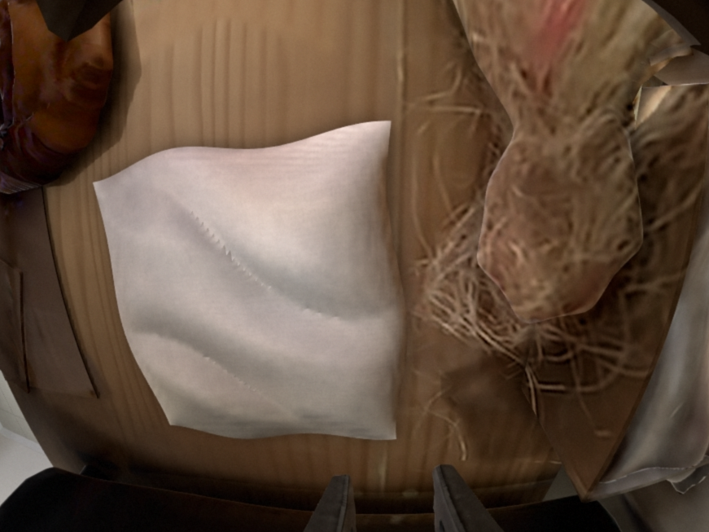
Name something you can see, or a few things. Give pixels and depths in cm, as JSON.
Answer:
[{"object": "white cloth", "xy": [302, 314], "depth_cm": 14.2}]

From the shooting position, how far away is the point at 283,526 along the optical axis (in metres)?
0.156

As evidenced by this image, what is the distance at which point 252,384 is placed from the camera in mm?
155

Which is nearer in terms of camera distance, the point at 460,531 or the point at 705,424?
the point at 460,531

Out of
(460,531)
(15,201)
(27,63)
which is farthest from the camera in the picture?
(15,201)

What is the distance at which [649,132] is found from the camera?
0.070m

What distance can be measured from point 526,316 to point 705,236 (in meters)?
0.060

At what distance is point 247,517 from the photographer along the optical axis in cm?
16.0

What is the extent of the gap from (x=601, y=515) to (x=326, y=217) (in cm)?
21.9

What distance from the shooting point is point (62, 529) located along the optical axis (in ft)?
0.426

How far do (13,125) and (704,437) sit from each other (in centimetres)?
32.0

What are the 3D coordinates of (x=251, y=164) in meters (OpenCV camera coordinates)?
(-0.038, -0.037, 0.125)

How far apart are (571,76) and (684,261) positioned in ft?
0.180

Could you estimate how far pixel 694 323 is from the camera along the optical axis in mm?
85

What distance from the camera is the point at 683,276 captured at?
62 mm

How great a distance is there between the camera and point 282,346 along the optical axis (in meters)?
0.145

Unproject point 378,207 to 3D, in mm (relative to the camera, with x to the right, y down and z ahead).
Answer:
(9, -21, 129)

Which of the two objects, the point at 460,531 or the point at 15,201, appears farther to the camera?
the point at 15,201
